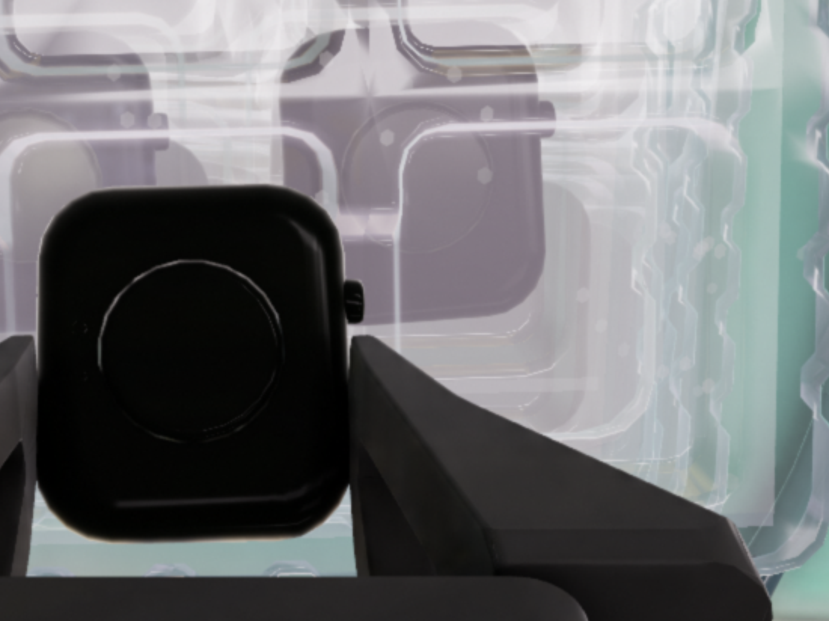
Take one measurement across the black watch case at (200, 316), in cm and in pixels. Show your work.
Physical size: about 4.4 cm
Opposite edges: (200, 185), (200, 542)
Apparent size = 542 - 185 = 357 px
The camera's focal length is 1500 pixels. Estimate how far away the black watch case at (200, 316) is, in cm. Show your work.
Depth = focal length * physical size / apparent size = 1500 * 4.4 / 357 = 18.5 cm
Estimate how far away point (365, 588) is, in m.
0.102
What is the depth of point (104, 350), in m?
0.182
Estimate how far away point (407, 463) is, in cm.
13.8
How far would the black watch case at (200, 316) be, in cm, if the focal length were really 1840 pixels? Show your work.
Depth = focal length * physical size / apparent size = 1840 * 4.4 / 357 = 22.7 cm
